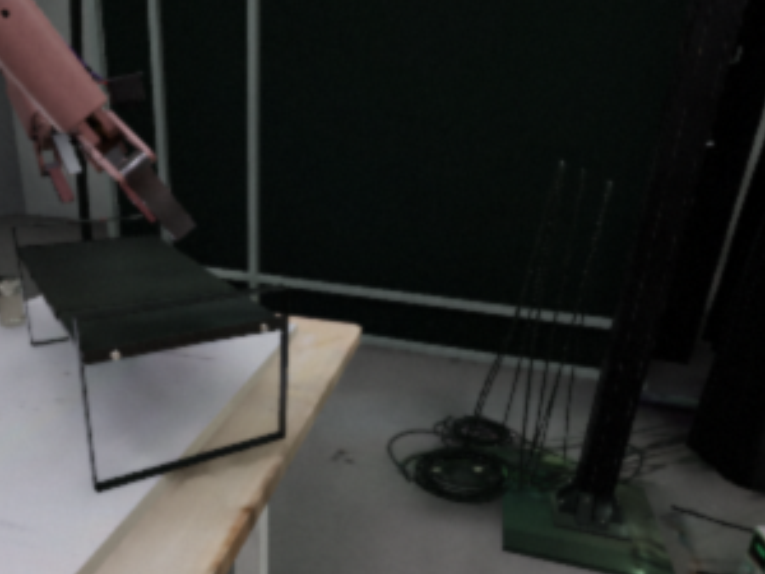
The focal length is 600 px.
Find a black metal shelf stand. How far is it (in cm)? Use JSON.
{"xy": [144, 294], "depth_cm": 69.1}
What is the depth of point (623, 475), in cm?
177.0
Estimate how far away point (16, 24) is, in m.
0.39
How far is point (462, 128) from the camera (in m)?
2.22
